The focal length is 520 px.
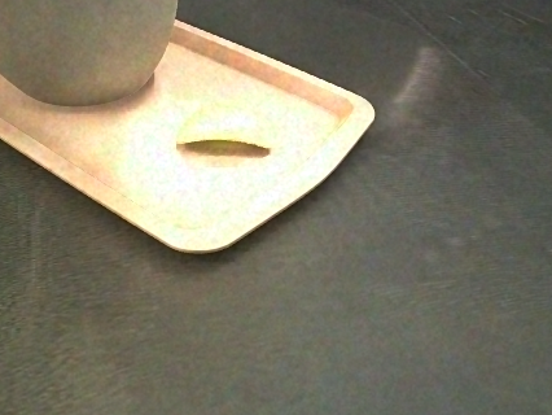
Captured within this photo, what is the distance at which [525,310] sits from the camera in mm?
205

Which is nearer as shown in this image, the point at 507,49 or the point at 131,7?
the point at 131,7

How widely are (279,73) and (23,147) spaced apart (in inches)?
5.81

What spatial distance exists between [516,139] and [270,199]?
0.158 m

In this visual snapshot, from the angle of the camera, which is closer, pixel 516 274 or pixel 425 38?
pixel 516 274

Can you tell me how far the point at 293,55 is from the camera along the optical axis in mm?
351

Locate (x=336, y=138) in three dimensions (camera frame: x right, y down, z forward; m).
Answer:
(0.030, -0.035, 0.262)

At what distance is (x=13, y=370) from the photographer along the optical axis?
17.3cm

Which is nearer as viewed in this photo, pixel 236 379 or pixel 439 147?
pixel 236 379

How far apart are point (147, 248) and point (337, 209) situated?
8.7 cm

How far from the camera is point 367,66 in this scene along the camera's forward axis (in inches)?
13.63

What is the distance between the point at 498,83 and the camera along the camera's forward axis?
1.119 feet

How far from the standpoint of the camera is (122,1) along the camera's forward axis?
0.236 metres

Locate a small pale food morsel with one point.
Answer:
[242, 127]

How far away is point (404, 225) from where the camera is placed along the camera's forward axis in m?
0.236

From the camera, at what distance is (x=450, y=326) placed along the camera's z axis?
19.7 cm

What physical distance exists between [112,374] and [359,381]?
0.083 m

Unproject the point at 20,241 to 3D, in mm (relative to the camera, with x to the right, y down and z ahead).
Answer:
(-104, 14, 213)
